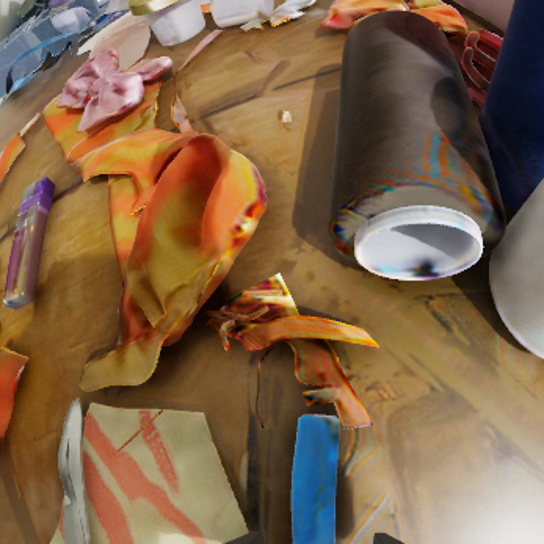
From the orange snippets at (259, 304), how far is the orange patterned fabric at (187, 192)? In the real scene, the orange snippets at (259, 304) and the orange patterned fabric at (187, 192) are separated by 2.1 inches, point to point.
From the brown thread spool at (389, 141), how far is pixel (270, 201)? In the real scene, the brown thread spool at (389, 141) and pixel (270, 201) are separated by 2.8 inches, point to point.
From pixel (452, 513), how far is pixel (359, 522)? In the real scene, pixel (452, 513) and pixel (359, 522) are separated by 1.2 inches, point to point.
